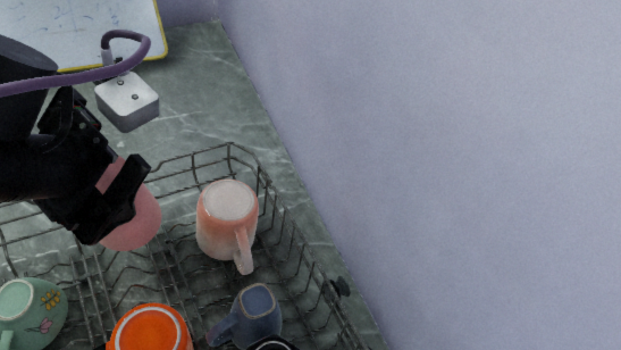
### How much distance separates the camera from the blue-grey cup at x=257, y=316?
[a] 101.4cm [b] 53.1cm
[b]

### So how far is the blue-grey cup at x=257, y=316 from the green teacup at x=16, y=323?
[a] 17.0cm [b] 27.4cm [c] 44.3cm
[b]

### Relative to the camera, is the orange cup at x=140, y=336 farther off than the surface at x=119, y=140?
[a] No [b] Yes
[a]

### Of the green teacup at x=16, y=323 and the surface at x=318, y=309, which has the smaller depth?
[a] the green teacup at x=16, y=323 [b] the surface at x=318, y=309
[a]

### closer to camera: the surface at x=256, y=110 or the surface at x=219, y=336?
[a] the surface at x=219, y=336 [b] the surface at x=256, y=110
[a]

